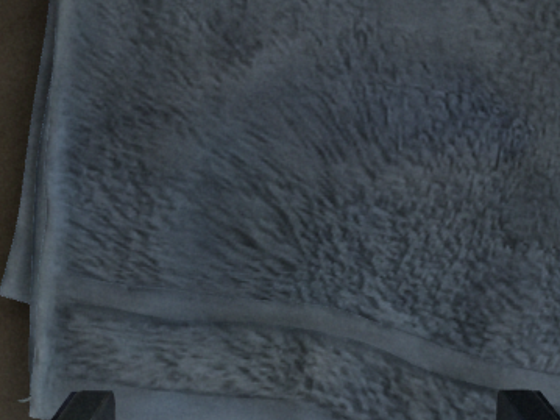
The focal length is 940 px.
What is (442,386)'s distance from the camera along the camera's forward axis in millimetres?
228

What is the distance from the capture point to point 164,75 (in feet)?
0.728

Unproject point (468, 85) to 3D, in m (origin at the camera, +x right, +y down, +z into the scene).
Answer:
(0.044, -0.029, 0.220)

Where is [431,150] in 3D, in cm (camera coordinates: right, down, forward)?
(3.5, -1.4, 21.8)

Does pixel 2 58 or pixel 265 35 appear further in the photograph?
pixel 2 58

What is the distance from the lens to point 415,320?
22.8cm

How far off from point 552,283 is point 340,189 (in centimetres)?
5.5

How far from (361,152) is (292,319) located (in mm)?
47

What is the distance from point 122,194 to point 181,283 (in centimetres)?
2.6

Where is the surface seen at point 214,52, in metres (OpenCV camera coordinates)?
(-0.015, -0.037, 0.222)

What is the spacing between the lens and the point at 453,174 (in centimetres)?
21.9

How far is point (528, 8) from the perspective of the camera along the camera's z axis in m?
0.219

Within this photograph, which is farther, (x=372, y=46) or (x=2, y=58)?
(x=2, y=58)

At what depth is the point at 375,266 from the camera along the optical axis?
0.224m

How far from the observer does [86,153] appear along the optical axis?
0.222 metres

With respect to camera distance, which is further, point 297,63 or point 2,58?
point 2,58

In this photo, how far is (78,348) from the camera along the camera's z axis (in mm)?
234

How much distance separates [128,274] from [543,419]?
0.112m

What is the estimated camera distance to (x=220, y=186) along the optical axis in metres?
0.220

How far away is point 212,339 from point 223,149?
4.8 cm
